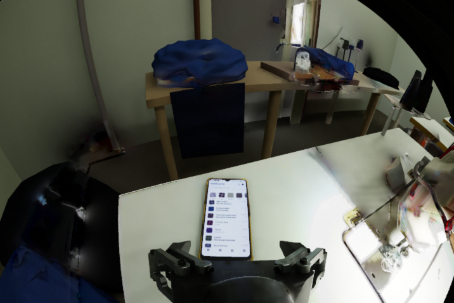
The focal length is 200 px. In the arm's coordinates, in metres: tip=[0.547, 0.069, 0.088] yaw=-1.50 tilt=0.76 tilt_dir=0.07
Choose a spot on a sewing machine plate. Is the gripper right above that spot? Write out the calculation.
Sewing machine plate: pixel (376, 265)
Going straight down, the gripper lands at: (233, 255)
Offset right in the picture ≈ 0.243 m
Offset up in the picture ≈ -0.041 m
Picture right, in the arm's axes = (cos(yaw), sin(yaw)) = (cos(-1.50), sin(-1.50)) = (0.071, -0.997)
Picture up, in the arm's axes = (-sin(yaw), cos(yaw)) = (0.997, 0.071)
Move = offset right × picture right + offset up × picture up = 0.243 × (0.071, -0.997) + (-0.041) × (0.997, 0.071) = (-0.024, -0.245) m
Goal = tip + move = (0.547, 0.069) + (-0.024, -0.245) = (0.523, -0.176) m
Distance to move = √((-0.024)² + (-0.245)²) = 0.246 m
Lined up (within 0.02 m)? 0.246 ≥ 0.02, so no
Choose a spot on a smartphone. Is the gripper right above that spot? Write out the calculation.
Smartphone: pixel (221, 197)
Going straight down, the gripper lands at: (233, 255)
Offset right in the picture ≈ -0.019 m
Offset up in the picture ≈ 0.106 m
Picture right, in the arm's axes = (cos(yaw), sin(yaw)) = (cos(-1.50), sin(-1.50)) = (0.071, -0.997)
Picture up, in the arm's axes = (-sin(yaw), cos(yaw)) = (0.997, 0.071)
Move = offset right × picture right + offset up × picture up = -0.019 × (0.071, -0.997) + 0.106 × (0.997, 0.071) = (0.104, 0.026) m
Goal = tip + move = (0.547, 0.069) + (0.104, 0.026) = (0.651, 0.095) m
Distance to move = √(0.104² + 0.026²) = 0.107 m
Lined up (within 0.02 m)? 0.107 ≥ 0.02, so no
